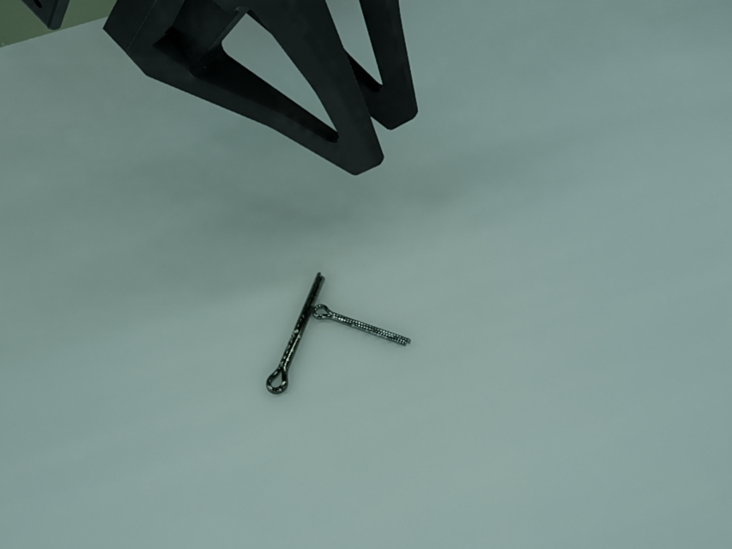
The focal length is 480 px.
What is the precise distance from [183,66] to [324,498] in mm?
144

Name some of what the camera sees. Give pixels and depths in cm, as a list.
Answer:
- small cotter pin [329,314]: 19.6 cm
- large cotter pin [303,314]: 19.6 cm

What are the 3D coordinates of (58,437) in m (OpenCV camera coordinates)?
(-0.117, 0.062, 0.181)

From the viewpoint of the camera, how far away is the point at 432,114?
0.257m

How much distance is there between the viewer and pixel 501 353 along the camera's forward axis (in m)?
0.184

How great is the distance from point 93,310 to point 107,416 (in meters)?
0.051

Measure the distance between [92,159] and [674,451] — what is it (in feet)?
0.976

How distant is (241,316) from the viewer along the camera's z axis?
0.664ft

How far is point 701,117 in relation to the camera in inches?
9.39

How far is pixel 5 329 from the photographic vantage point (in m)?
0.209

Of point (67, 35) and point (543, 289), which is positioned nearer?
point (543, 289)

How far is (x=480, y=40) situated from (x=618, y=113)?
9.2cm

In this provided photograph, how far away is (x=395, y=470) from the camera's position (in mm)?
165

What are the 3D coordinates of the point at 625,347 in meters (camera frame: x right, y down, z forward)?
(0.095, 0.027, 0.181)

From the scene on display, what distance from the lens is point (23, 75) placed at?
31.3 centimetres

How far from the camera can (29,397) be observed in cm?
19.1

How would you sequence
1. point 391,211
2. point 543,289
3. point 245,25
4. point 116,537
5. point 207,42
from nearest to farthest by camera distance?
point 207,42 < point 116,537 < point 543,289 < point 391,211 < point 245,25

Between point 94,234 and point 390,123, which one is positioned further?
point 94,234
